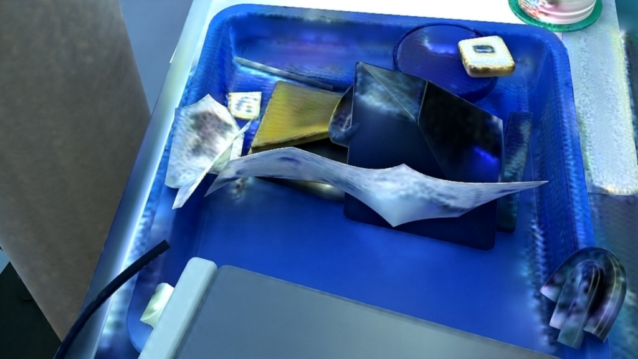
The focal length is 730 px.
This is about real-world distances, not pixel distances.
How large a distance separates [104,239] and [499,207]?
32.6 cm

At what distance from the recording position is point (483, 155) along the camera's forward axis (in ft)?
1.318

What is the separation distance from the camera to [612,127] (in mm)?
464

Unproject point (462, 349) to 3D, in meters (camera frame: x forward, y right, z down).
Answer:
(0.232, 0.046, 0.054)

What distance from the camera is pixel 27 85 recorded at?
453mm

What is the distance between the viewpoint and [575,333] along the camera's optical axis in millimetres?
336

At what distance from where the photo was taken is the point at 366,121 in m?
0.388

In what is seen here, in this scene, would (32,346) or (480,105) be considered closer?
(480,105)

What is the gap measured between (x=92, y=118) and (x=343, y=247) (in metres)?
0.209

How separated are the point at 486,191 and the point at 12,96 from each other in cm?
29.4

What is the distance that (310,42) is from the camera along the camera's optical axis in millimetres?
505

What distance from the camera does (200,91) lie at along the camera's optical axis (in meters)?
0.451

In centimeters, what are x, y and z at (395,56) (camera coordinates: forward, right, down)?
(45.3, 4.8, -7.6)

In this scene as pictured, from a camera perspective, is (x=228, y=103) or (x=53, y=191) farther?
(x=53, y=191)

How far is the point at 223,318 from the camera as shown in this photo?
0.241 metres

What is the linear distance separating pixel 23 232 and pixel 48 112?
0.437 feet

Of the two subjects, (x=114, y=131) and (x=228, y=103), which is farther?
(x=114, y=131)

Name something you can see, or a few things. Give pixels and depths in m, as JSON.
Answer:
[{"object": "thin grey stick", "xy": [263, 68], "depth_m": 0.496}, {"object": "crumpled white sheet", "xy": [208, 133], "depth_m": 0.431}, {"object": "small white block", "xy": [474, 60], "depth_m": 0.442}]
